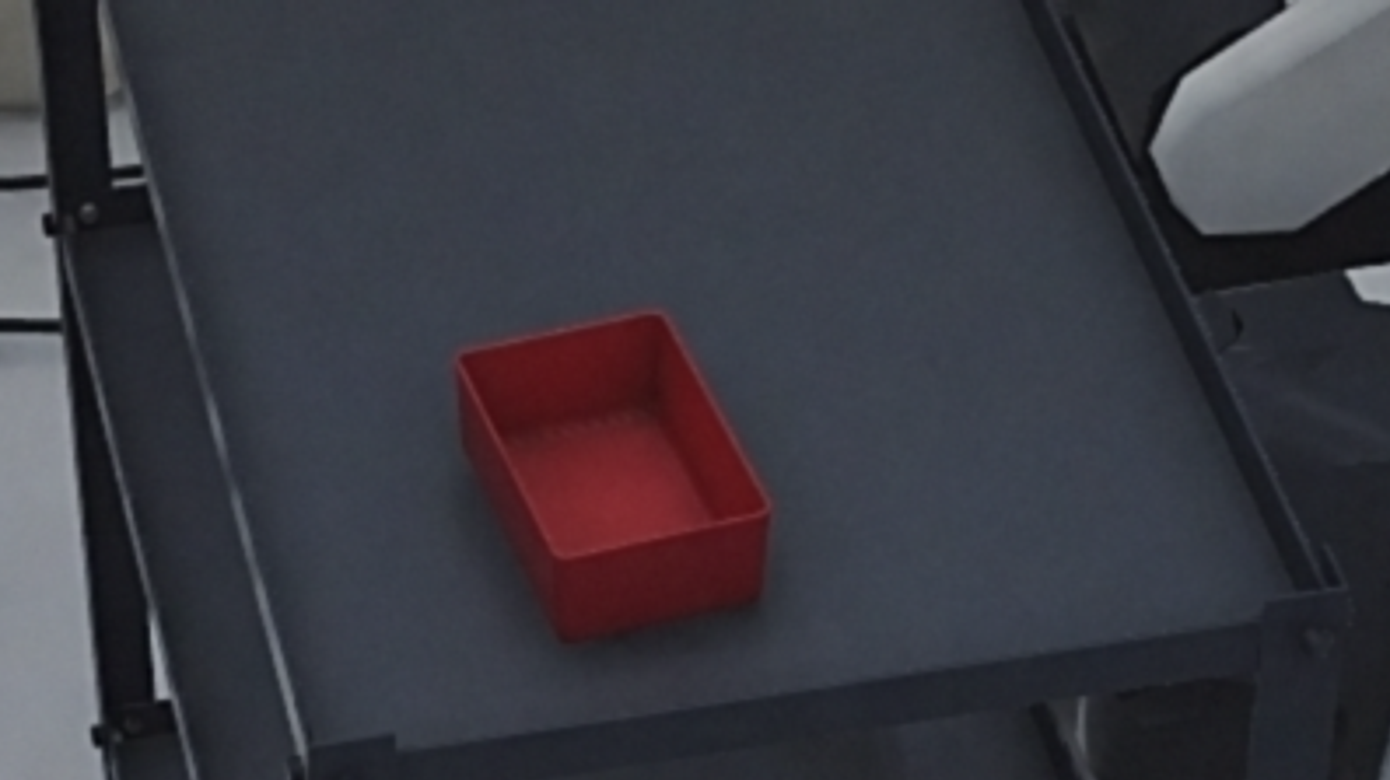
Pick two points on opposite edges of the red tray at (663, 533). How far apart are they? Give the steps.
Real size ≈ 9.2 cm
Opposite edges: (504, 528), (724, 418)
Apparent size = √((724 - 504)² + (528 - 418)²) = 246 px
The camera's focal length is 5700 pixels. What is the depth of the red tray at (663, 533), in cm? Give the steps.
Distance = focal length · real size / apparent size = 5700 · 9.2 / 246 = 213.2 cm
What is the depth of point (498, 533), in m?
2.15
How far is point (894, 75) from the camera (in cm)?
236.4
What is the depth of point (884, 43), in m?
2.38
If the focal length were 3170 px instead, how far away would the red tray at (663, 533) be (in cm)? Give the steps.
Distance = focal length · real size / apparent size = 3170 · 9.2 / 246 = 118.6 cm
